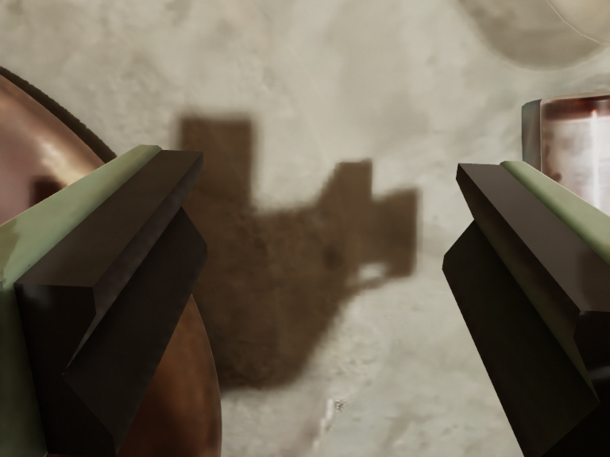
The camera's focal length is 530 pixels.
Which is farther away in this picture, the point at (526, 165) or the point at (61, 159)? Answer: the point at (61, 159)
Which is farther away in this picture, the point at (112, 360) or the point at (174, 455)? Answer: the point at (174, 455)
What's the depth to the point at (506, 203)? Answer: roughly 3.0 inches
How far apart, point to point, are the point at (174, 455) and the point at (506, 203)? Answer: roughly 5.7 inches
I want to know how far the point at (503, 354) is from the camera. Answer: roughly 2.8 inches
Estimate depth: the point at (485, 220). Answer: roughly 3.1 inches
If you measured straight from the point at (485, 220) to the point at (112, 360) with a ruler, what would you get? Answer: roughly 2.1 inches
